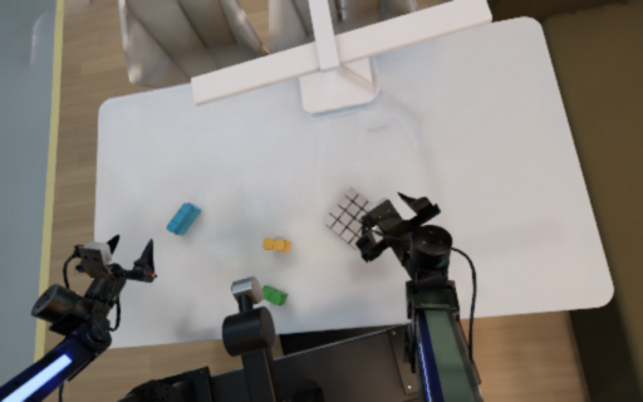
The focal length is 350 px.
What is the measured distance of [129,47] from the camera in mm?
1121

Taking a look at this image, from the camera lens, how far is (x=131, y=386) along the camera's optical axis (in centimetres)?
173.1

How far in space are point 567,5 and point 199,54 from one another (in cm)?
140.6

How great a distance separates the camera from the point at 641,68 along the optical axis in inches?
48.52

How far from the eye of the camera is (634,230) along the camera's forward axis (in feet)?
3.729

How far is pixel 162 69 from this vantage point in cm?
127.3

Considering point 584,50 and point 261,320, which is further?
point 584,50

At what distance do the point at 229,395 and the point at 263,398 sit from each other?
0.967 feet

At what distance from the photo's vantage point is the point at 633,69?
1.236 meters

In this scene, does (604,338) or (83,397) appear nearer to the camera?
(604,338)

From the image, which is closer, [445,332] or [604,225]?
[445,332]

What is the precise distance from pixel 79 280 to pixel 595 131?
8.141 feet

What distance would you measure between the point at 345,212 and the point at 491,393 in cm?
115.3

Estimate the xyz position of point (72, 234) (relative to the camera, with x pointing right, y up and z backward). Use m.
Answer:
(-1.411, -0.188, -1.957)

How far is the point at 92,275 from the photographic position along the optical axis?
692 millimetres

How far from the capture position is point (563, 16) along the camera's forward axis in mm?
1316

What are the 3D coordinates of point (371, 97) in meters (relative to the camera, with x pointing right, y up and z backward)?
(0.143, 0.298, -0.995)
